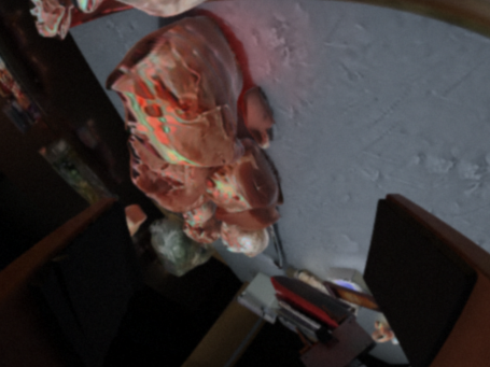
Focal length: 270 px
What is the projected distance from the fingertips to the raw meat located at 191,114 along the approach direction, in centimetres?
22.3
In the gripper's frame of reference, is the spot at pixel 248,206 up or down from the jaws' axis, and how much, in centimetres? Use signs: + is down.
+13.6
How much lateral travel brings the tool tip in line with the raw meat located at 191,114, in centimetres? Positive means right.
-6.1
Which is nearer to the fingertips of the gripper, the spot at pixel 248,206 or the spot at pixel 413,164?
spot at pixel 413,164
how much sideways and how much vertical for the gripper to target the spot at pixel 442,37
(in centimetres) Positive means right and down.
+14.8, -10.3
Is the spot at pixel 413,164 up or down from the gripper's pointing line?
down
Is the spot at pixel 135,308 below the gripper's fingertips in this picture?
yes
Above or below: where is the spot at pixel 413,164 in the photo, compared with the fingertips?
above
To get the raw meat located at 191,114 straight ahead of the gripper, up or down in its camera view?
up
